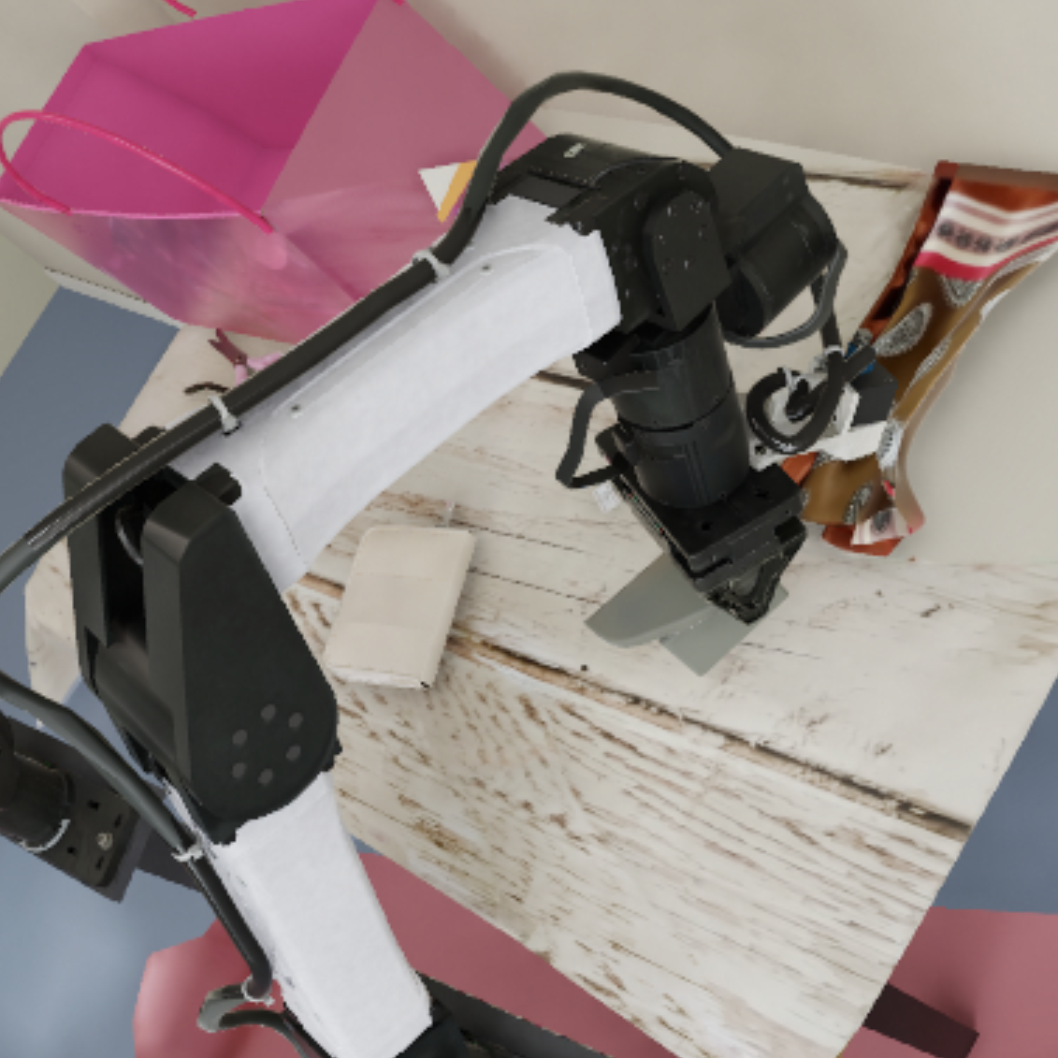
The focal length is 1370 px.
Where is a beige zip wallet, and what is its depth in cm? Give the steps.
Pixel: (391, 587)
Edges: (373, 684), (421, 527)
Apparent size = √((421 − 373)² + (684 − 527)²) = 164 px
Actual size ≈ 11.5 cm
Distance = focal length × actual size / apparent size = 1370 × 11.5 / 164 = 96.1 cm
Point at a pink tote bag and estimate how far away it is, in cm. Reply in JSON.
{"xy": [338, 127], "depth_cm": 94.8}
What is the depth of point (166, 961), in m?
1.389
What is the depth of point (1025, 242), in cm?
78.4
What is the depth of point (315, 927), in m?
0.564
